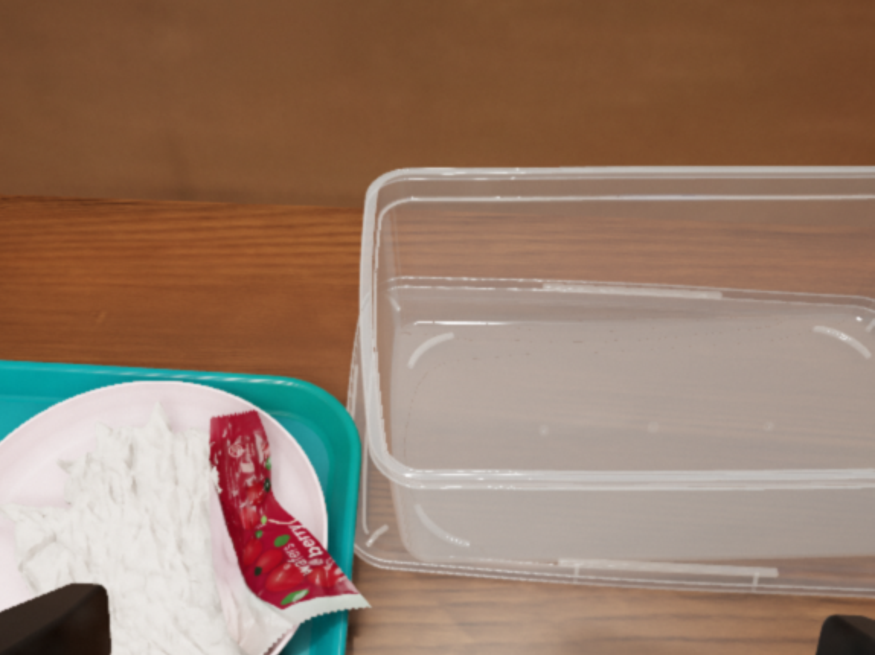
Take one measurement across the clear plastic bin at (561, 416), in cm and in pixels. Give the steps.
Real size: about 19.8 cm
Edge pixels: (617, 166), (617, 560)
Size in the image = 560 - 166 = 394 px
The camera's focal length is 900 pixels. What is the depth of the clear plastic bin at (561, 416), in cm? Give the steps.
Depth = focal length * real size / size in the image = 900 * 19.8 / 394 = 45.2 cm
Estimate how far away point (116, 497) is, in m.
0.432
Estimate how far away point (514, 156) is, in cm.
55.1
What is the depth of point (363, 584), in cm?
45.0
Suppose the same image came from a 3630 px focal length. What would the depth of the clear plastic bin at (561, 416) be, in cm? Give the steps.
Depth = focal length * real size / size in the image = 3630 * 19.8 / 394 = 182.4 cm
